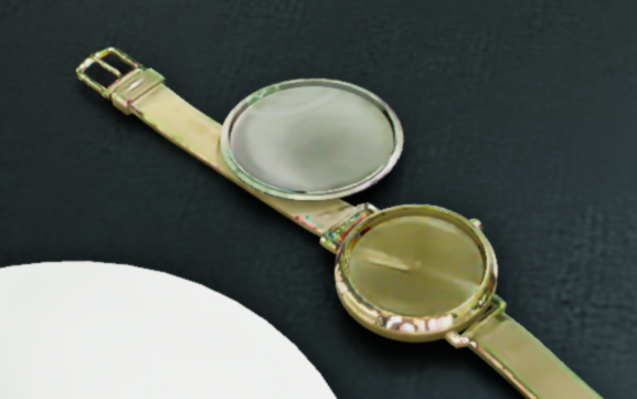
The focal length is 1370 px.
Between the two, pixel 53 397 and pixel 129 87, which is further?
pixel 129 87

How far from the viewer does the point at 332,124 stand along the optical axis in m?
0.30

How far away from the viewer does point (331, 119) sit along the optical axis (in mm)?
298

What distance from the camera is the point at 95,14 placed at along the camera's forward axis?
0.33 metres

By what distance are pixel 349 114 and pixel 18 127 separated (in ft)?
0.24

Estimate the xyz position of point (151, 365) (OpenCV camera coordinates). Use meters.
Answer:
(-0.029, 0.029, 0.236)

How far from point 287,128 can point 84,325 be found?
7.3 cm

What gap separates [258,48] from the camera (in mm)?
318

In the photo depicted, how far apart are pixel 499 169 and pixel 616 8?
0.195ft

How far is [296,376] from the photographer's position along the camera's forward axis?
0.24 metres

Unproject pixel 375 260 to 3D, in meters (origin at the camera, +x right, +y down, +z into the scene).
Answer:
(0.011, 0.012, 0.265)

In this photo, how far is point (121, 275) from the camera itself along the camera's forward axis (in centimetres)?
25.4

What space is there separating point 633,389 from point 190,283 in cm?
8.3

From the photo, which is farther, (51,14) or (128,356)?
(51,14)

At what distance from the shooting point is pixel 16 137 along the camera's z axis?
30.2 centimetres

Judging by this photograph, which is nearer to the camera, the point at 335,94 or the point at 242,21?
the point at 335,94

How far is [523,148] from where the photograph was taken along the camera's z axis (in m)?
0.29
